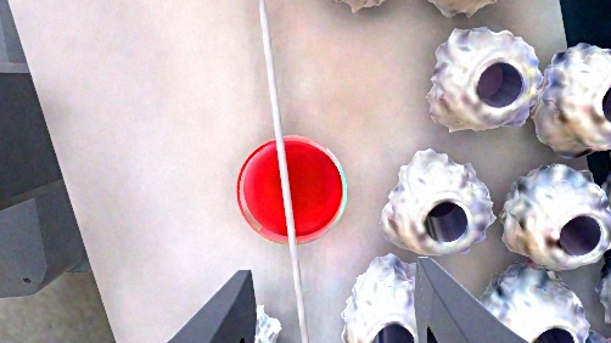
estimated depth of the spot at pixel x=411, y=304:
0.18 m
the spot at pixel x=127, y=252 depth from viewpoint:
0.22 m
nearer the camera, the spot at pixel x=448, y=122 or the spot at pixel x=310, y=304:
the spot at pixel x=448, y=122
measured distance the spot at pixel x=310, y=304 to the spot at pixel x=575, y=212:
0.11 m
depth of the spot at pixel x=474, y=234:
0.17 m
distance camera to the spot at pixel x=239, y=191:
0.20 m
